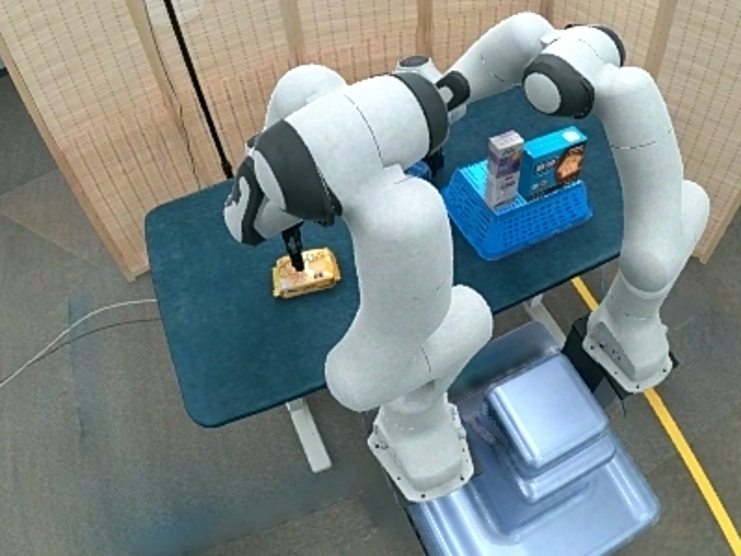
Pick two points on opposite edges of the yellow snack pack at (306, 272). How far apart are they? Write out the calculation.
Actual size ≈ 15.3 cm
Edges: (273, 280), (336, 265)
Size in the image = √((336 - 273)² + (280 - 265)²) = 65 px
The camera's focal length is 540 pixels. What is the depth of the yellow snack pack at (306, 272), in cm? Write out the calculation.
Depth = focal length × actual size / size in the image = 540 × 15.3 / 65 = 127.1 cm
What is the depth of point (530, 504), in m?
0.968
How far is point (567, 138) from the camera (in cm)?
114.3
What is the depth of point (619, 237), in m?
1.255
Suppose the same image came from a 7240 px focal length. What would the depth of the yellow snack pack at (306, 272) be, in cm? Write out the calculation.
Depth = focal length × actual size / size in the image = 7240 × 15.3 / 65 = 1704.2 cm
